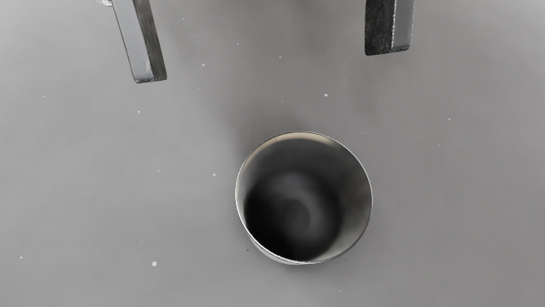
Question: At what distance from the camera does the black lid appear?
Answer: 5.7 in

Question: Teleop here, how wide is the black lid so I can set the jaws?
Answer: 2.2 in

